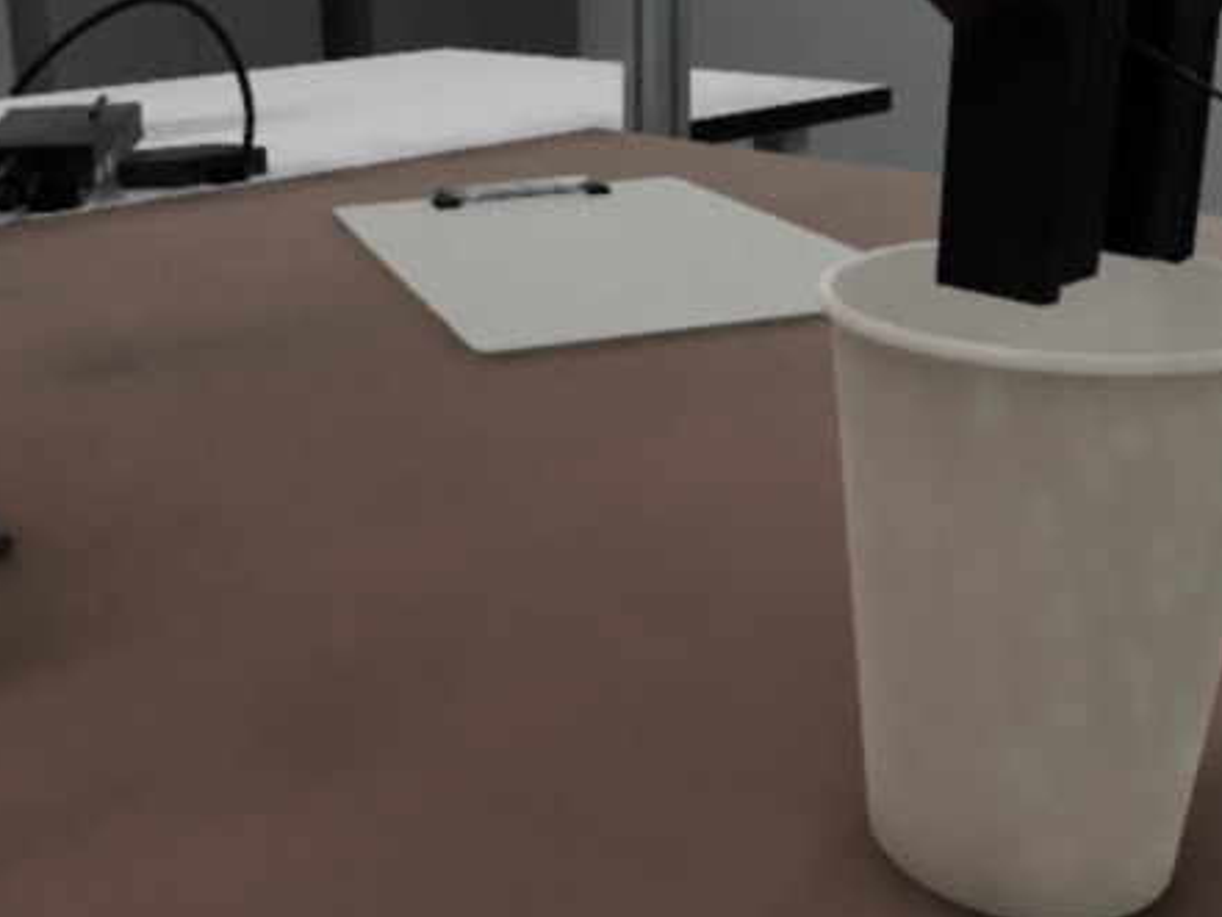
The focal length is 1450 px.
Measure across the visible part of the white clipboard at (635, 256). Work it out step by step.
Actual size ≈ 22.2 cm
Edges: (396, 279), (830, 239)
Size in pixels = √((830 − 396)² + (279 − 239)²) = 436 px
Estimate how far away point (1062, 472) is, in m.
0.22
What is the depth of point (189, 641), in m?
0.36
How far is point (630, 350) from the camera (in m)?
0.57
